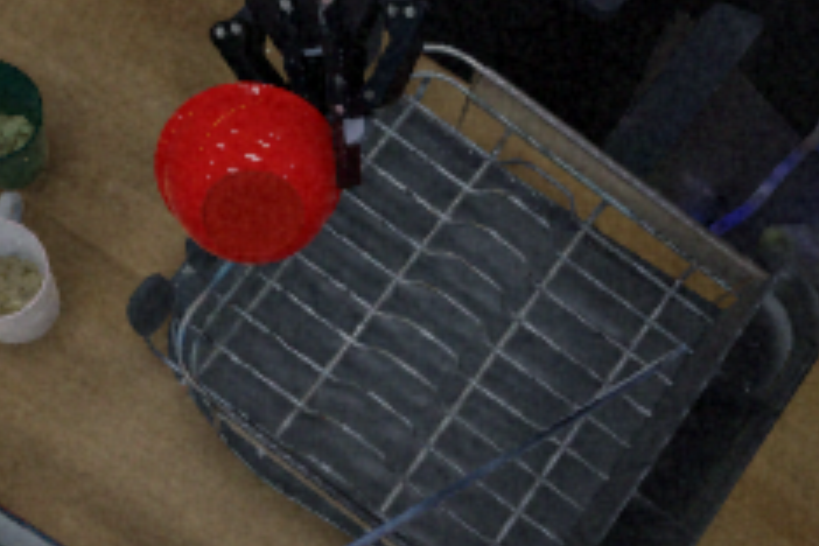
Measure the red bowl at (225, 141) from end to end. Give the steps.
Actual span ≈ 9.9 cm
Endpoints: (231, 84), (262, 265)
Apparent span = √((262 − 231)² + (265 − 84)²) = 184 px
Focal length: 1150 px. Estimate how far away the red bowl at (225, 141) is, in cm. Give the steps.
Distance = focal length × actual span / apparent span = 1150 × 9.9 / 184 = 61.9 cm
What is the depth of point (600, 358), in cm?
87.9
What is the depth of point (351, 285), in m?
0.872
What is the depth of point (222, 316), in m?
0.859
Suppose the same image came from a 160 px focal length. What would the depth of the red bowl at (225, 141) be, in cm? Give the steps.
Distance = focal length × actual span / apparent span = 160 × 9.9 / 184 = 8.6 cm
